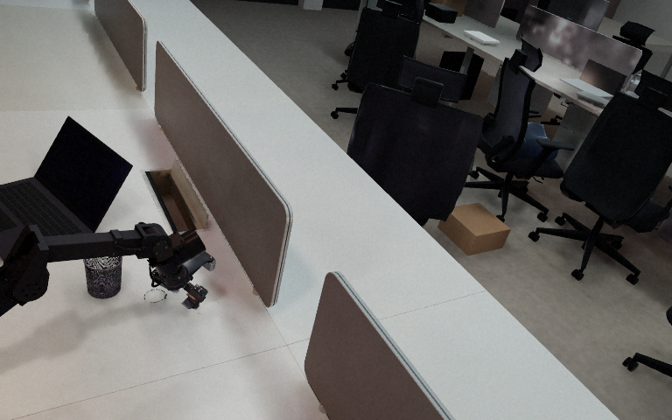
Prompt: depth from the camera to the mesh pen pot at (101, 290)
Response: Roughly 137 cm.

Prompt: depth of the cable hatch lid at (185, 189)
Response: Roughly 181 cm.

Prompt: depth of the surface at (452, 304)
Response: Roughly 161 cm.

